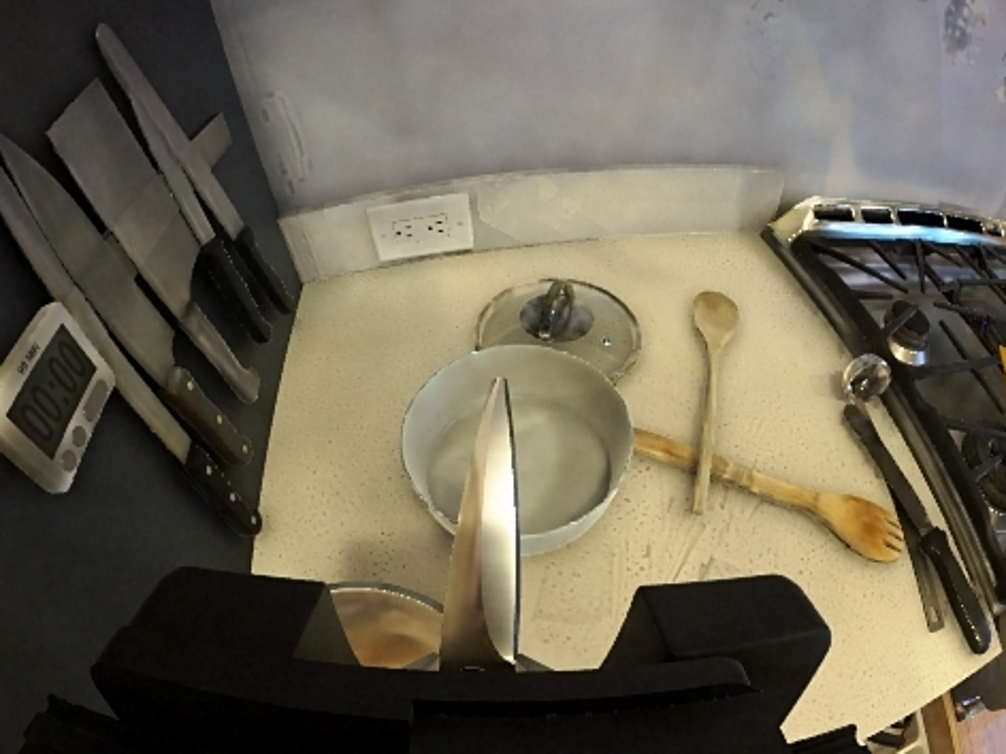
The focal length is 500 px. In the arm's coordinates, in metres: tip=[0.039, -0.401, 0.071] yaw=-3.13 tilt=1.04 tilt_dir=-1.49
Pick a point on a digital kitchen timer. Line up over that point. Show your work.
Digital kitchen timer: at (26, 399)
Where the gripper would land: (501, 700)
Gap right in the picture ≈ -0.192 m
Gap up in the picture ≈ 0.071 m
Picture right, in the arm's axes = (cos(yaw), sin(yaw)) = (cos(-3.13), sin(-3.13)) = (-1.000, -0.012)
Picture up, in the arm's axes = (-sin(yaw), cos(yaw)) = (0.012, -1.000)
Move = gap right * picture right + gap up * picture up = -0.192 * (-1.000, -0.012) + 0.071 * (0.012, -1.000) = (0.193, -0.069) m
Target = tip + move = (0.039, -0.401) + (0.193, -0.069) = (0.232, -0.470) m
Distance to move = sqrt(0.193^2 + (-0.069)^2) = 0.205 m
Lined up before moving (within 0.02 m)? 0.205 >= 0.02, so no
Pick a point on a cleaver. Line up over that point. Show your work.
Cleaver: at (120, 158)
Where the gripper would land: (501, 700)
Gap right in the picture ≈ -0.227 m
Gap up in the picture ≈ 0.246 m
Picture right, in the arm's axes = (cos(yaw), sin(yaw)) = (cos(-3.13), sin(-3.13)) = (-1.000, -0.012)
Picture up, in the arm's axes = (-sin(yaw), cos(yaw)) = (0.012, -1.000)
Move = gap right * picture right + gap up * picture up = -0.227 * (-1.000, -0.012) + 0.246 * (0.012, -1.000) = (0.230, -0.243) m
Target = tip + move = (0.039, -0.401) + (0.230, -0.243) = (0.269, -0.644) m
Distance to move = sqrt(0.230^2 + (-0.243)^2) = 0.335 m
Lined up before moving (within 0.02 m)? 0.335 >= 0.02, so no
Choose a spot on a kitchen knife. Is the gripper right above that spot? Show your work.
Kitchen knife: at (231, 220)
Where the gripper would land: (501, 700)
Gap right in the picture ≈ -0.238 m
Gap up in the picture ≈ 0.357 m
Picture right, in the arm's axes = (cos(yaw), sin(yaw)) = (cos(-3.13), sin(-3.13)) = (-1.000, -0.012)
Picture up, in the arm's axes = (-sin(yaw), cos(yaw)) = (0.012, -1.000)
Move = gap right * picture right + gap up * picture up = -0.238 * (-1.000, -0.012) + 0.357 * (0.012, -1.000) = (0.242, -0.354) m
Target = tip + move = (0.039, -0.401) + (0.242, -0.354) = (0.281, -0.755) m
Distance to move = sqrt(0.242^2 + (-0.354)^2) = 0.429 m
Lined up (within 0.02 m)? 0.429 >= 0.02, so no
